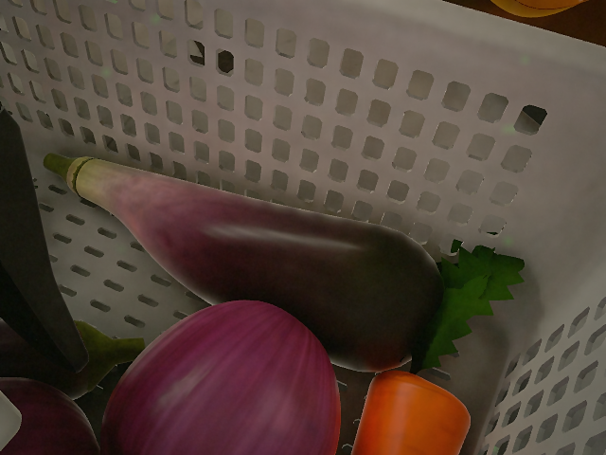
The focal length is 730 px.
Between the point at (150,84) and the point at (585,146), the one that lies farther from the camera is the point at (150,84).
The actual distance between the orange carrot at (410,408) and the point at (375,226) is close to 0.06 m.
By my estimate, the white plastic basket at (554,244) is 0.22 m from the camera.
Measured from the camera, the orange carrot at (410,408) is 0.21 m away.
The picture puts the point at (482,329) at a depth of 0.25 m.
